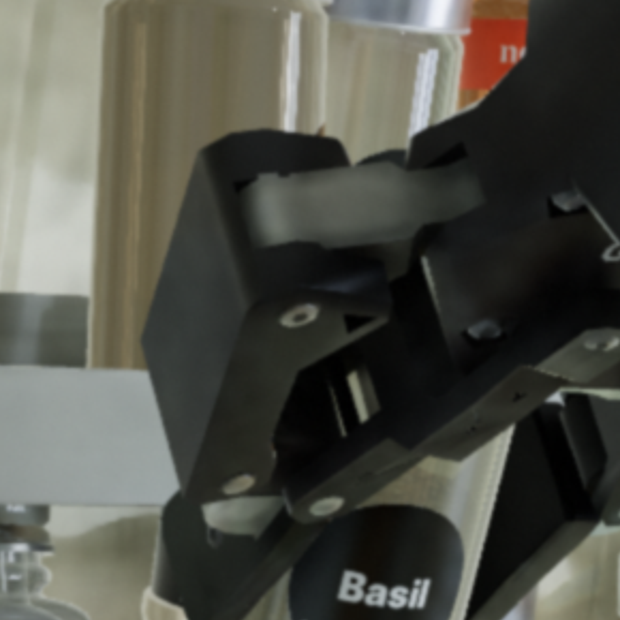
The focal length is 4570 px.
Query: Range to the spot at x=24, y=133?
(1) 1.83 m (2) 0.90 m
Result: (2) 0.90 m
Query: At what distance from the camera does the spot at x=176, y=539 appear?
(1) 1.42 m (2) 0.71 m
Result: (2) 0.71 m
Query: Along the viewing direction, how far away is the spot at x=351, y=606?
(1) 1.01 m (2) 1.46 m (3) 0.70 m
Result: (3) 0.70 m
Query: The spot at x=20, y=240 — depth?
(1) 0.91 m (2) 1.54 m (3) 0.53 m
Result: (1) 0.91 m
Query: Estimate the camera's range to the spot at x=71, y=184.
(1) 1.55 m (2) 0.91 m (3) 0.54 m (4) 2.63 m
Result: (2) 0.91 m
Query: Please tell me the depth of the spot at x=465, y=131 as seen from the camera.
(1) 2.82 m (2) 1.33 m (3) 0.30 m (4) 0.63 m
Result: (4) 0.63 m
